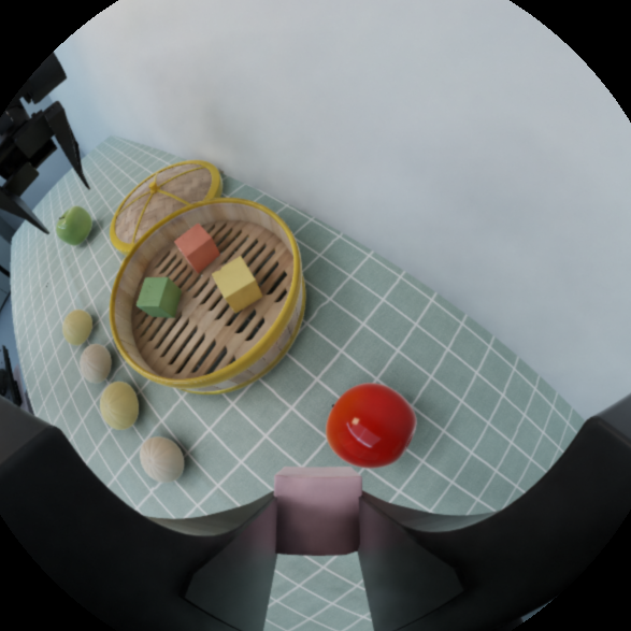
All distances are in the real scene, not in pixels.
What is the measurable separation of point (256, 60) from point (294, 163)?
0.135 metres

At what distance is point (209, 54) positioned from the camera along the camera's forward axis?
0.544 feet

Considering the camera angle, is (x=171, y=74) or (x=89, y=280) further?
(x=89, y=280)

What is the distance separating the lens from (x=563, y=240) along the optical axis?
0.406 ft

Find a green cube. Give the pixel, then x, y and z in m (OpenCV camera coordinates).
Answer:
(158, 301), at (-0.156, -0.014, 0.222)

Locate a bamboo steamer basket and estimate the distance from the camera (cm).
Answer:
(154,254), 28.3 cm

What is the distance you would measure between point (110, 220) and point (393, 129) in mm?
507

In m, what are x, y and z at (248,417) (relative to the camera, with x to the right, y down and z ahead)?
(-0.067, 0.103, 0.238)

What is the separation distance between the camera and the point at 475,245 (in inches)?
7.78

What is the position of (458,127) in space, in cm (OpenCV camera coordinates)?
(10.0, -13.2, 12.6)

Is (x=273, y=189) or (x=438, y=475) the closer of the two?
(x=438, y=475)

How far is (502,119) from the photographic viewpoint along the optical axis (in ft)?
0.323

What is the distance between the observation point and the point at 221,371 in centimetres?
19.0

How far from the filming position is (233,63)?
0.559 ft

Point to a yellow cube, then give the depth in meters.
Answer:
(240, 295), 0.231 meters

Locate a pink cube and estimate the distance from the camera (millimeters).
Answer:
(327, 505), 77 millimeters

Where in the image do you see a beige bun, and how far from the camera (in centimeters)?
(169, 460), 19.2 centimeters

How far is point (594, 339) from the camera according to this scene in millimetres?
143

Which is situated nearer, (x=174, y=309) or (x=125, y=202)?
(x=174, y=309)

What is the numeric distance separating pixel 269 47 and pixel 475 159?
20.7 cm

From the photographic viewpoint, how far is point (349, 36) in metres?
0.104

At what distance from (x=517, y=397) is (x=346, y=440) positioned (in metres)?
0.234

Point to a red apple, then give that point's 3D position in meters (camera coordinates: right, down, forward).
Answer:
(374, 422), at (0.041, 0.075, 0.165)
